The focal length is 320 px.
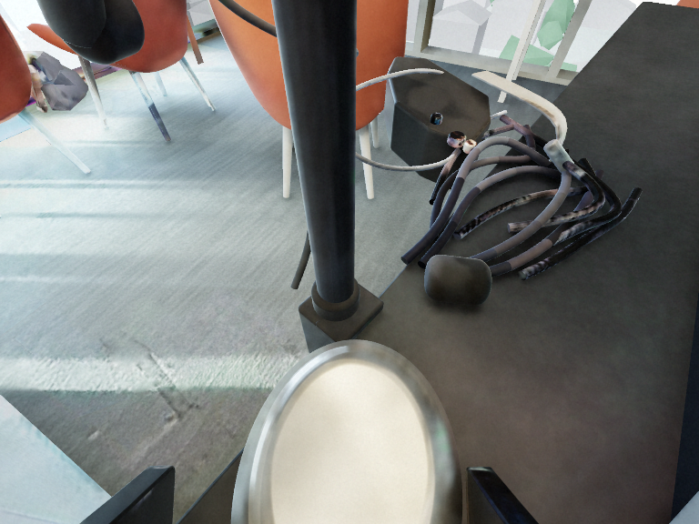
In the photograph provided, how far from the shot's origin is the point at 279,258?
1192mm

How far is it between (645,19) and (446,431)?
0.75m

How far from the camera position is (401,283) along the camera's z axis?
0.18 meters

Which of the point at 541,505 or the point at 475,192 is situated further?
the point at 475,192

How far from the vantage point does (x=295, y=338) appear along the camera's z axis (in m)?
0.99

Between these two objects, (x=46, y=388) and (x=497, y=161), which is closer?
(x=497, y=161)

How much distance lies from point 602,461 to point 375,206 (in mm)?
1291

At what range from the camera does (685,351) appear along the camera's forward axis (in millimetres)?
158

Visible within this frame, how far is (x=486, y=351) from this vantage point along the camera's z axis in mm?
158

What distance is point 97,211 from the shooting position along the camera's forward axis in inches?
53.53

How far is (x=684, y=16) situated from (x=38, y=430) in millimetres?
1623

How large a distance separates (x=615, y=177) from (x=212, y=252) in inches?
47.79

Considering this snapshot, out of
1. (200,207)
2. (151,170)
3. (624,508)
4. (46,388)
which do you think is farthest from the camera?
(151,170)

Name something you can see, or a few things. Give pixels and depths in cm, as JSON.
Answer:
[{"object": "chair", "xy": [20, 74], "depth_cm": 120.3}]

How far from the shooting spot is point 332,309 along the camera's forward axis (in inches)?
5.99

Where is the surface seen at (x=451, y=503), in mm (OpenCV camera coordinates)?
(24, 57, 75)

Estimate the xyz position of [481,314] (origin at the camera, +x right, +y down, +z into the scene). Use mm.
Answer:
(72, 28, 171)

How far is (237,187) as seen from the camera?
4.788ft
